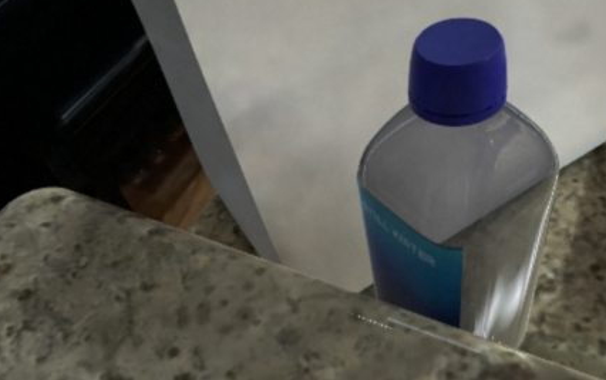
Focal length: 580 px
<question>When you look at this photo, can you tell me which of the two, the point at <36, 59> or the point at <364, 345>, is positioned farther away from the camera that took it?</question>
<answer>the point at <36, 59></answer>
<question>Which object lies further away from the lens, the point at <154, 209> or the point at <444, 97>?</question>
<answer>the point at <154, 209></answer>
<question>Need to know the nearer one: the point at <195, 242> or the point at <352, 236>.</question>
<answer>the point at <195, 242></answer>
